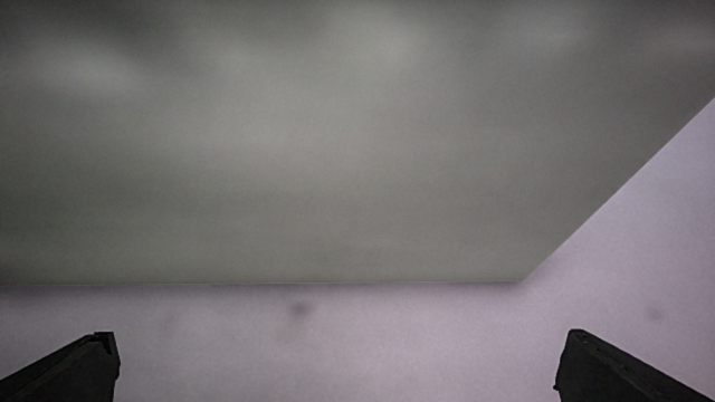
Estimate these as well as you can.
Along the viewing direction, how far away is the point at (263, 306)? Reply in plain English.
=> The point at (263, 306) has a depth from the camera of 19.0 centimeters.
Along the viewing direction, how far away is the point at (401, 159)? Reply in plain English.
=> The point at (401, 159) has a depth from the camera of 12.5 centimeters.
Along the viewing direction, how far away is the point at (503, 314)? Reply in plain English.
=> The point at (503, 314) has a depth from the camera of 19.9 centimeters.
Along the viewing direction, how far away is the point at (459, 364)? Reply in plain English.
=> The point at (459, 364) has a depth from the camera of 18.6 centimeters.
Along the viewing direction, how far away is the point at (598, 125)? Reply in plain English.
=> The point at (598, 125) has a depth from the camera of 11.8 centimeters.
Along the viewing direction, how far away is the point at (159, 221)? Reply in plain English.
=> The point at (159, 221) has a depth from the camera of 14.6 centimeters.
